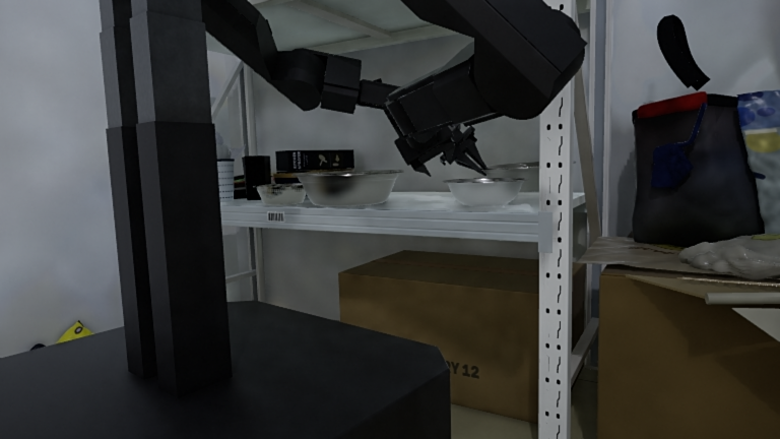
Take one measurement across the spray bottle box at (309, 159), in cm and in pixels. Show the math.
Physical size ≈ 23.6 cm
Edge pixels: (276, 160), (354, 158)
Apparent size = sqrt((354 - 276)^2 + (160 - 158)^2) = 78 px
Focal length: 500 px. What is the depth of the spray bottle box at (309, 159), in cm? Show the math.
Distance from the camera = focal length * physical size / apparent size = 500 * 23.6 / 78 = 151.3 cm
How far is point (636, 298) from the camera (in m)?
0.769
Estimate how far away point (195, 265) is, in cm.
65.3
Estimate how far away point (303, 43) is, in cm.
153.9
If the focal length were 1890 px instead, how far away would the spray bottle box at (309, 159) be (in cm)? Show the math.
Distance from the camera = focal length * physical size / apparent size = 1890 * 23.6 / 78 = 571.8 cm
